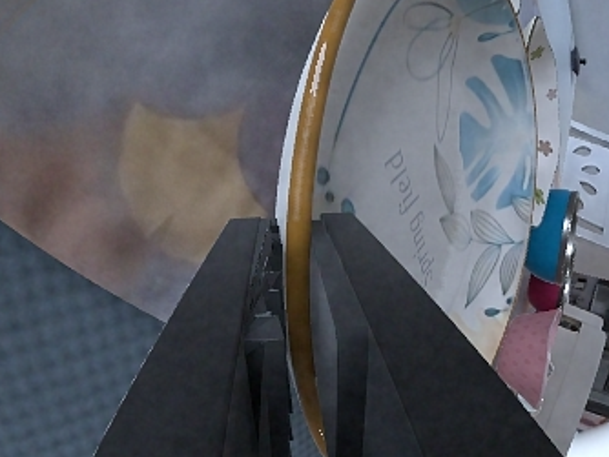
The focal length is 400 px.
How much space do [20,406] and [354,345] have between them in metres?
0.100

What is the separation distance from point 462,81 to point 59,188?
0.552ft

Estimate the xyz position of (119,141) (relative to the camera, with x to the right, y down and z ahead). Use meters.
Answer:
(-0.048, -0.024, 0.096)

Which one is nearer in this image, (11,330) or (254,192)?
(11,330)

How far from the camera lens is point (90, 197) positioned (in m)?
0.091

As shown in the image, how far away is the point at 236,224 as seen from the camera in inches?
2.91

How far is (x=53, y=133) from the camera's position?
0.266ft

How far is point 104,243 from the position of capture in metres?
0.095

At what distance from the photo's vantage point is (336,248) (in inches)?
2.28

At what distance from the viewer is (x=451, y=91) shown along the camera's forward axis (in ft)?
0.534

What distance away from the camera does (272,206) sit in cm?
13.8

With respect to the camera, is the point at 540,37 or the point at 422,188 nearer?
the point at 422,188

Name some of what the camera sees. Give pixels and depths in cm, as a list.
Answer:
- pink patterned bowl [533, 335]: 45.0 cm

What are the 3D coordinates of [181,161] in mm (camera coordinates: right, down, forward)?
(-35, -20, 111)

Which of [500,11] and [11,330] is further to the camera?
[500,11]

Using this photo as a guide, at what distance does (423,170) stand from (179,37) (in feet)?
0.325

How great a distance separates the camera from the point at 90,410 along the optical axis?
3.87 inches

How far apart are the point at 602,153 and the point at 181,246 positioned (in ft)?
3.790
